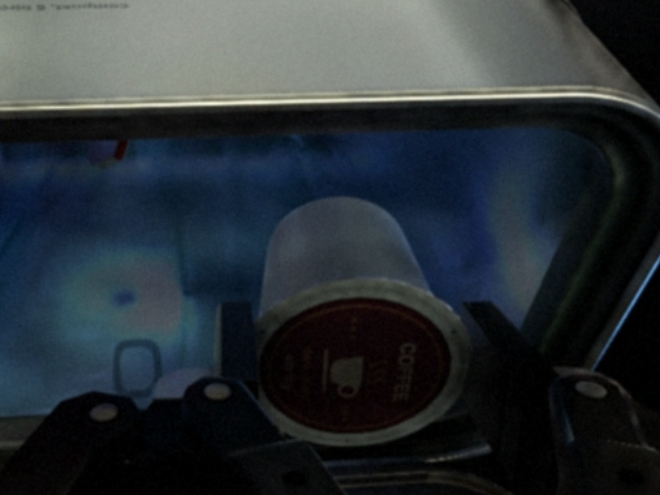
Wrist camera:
What's the depth of the coffee pod @ (320, 322) in this frame (centimetres)? Tell me briefly. Answer: Looking through the camera, the coffee pod @ (320, 322) is about 15.5 cm away.
Give me the direct distance from the coffee pod @ (320, 322) to the spot at pixel (412, 460). In centimetres, please. Tell me briefly. Answer: Between the coffee pod @ (320, 322) and the spot at pixel (412, 460), the distance is 7.4 cm.
Is distance camera to the spot at pixel (475, 399) smaller than 11 cm? Write 1 for yes and 0 for no. Answer: 0
How far back from the lens is the spot at pixel (67, 125) (centimetres)? Tell me briefly. Answer: The camera is separated from the spot at pixel (67, 125) by 11.9 cm.
